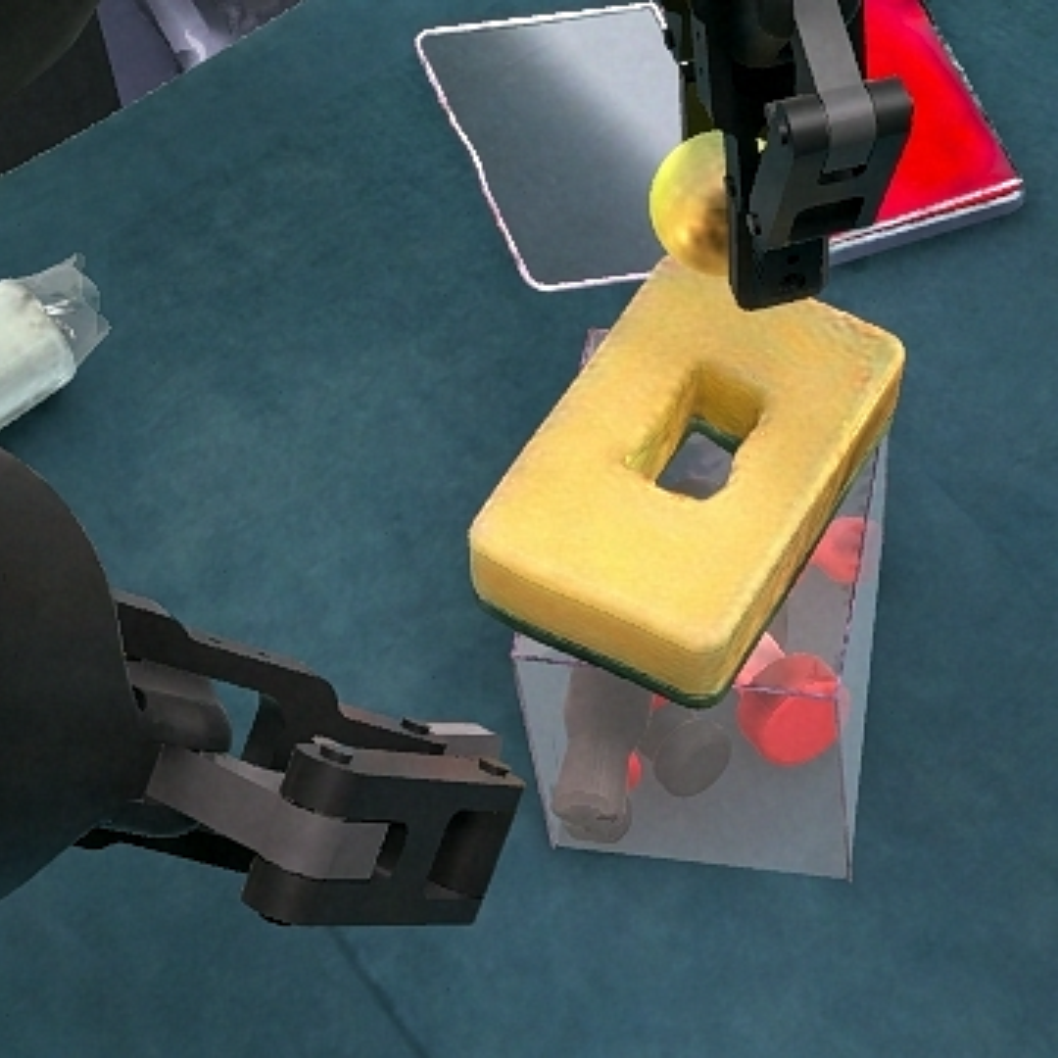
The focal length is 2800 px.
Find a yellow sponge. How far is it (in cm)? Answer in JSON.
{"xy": [612, 551], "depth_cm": 66.6}
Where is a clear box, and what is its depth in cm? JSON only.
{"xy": [736, 765], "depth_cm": 70.3}
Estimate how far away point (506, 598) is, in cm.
68.0
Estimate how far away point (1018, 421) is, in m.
0.824
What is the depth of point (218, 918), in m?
0.743
